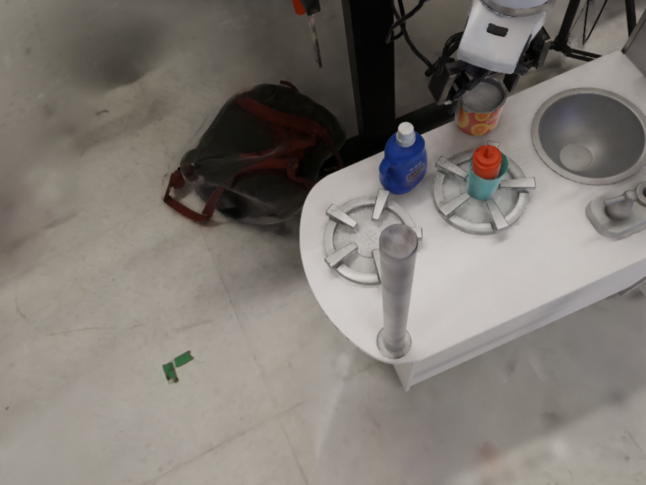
Depth-wise, the sink bowl or the faucet handle: which comes first?
A: the faucet handle
B: the sink bowl
A
Planning a pinch grasp: is the orange-red ketchup bottle seen at (486, 157) narrower than the 0.02 m finger gap?
A: Yes
B: No
B
